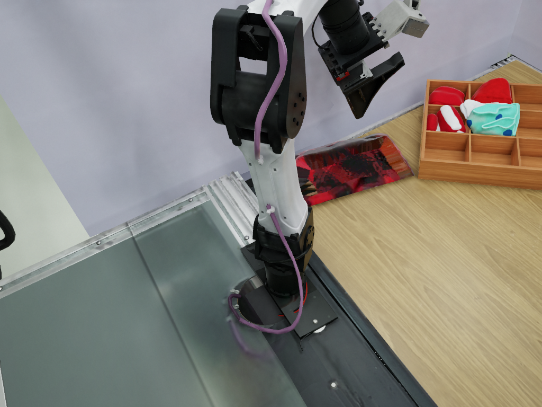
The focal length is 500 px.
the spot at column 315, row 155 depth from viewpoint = 102.3 centimetres
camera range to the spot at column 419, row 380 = 71.4 centimetres
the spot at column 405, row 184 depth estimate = 96.4 centimetres
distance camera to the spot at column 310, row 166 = 100.4 centimetres
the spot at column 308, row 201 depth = 95.0 centimetres
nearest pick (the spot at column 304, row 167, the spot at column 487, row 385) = The spot at column 487, row 385
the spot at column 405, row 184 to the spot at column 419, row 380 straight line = 38.6 centimetres
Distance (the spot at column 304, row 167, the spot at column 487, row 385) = 50.6 centimetres
